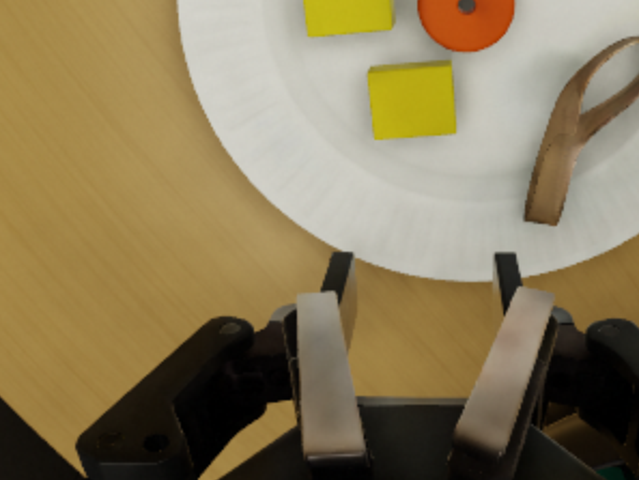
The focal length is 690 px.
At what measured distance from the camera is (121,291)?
33.5 centimetres

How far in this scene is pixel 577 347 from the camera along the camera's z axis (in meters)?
0.16

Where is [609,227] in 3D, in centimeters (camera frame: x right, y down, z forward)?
(11.5, -0.4, 25.8)

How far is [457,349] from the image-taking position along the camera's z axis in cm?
31.7

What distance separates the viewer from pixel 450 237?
0.27 meters

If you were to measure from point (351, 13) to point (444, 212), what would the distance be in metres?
0.09

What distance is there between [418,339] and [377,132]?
106mm

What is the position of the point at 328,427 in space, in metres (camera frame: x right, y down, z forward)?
(0.001, 0.035, 0.126)

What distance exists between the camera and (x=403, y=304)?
1.018 ft

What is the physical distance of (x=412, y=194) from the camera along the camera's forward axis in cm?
27.4

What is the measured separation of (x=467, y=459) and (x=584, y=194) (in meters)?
0.17

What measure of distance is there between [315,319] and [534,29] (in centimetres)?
15.3

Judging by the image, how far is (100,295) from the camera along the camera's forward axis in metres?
0.34

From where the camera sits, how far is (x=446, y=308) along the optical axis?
308 mm
